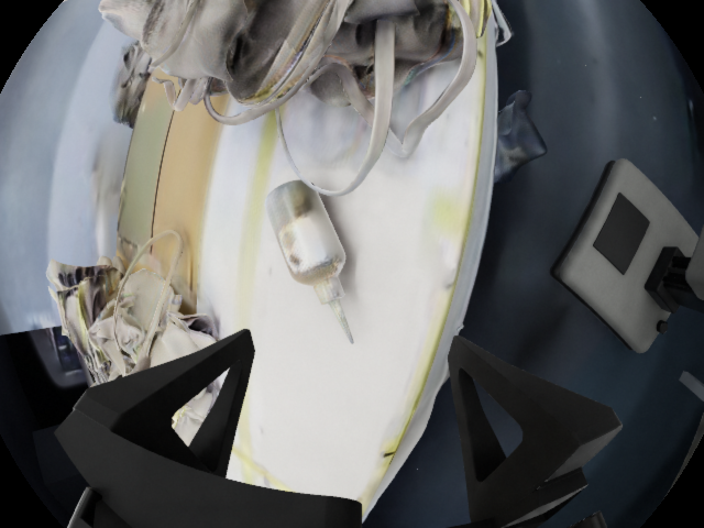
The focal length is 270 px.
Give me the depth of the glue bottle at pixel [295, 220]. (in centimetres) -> Somewhere near 25.1 centimetres.
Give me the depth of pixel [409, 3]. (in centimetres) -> Somewhere near 12.3 centimetres.
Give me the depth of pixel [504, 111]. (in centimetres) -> Somewhere near 33.4 centimetres.
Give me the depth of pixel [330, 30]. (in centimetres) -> Somewhere near 12.7 centimetres.
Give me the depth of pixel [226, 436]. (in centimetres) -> Somewhere near 8.0 centimetres.
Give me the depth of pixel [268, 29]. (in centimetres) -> Somewhere near 15.0 centimetres.
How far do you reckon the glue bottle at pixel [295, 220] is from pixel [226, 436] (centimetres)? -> 20.1 centimetres or so.
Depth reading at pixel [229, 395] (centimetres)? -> Looks like 9.1 centimetres.
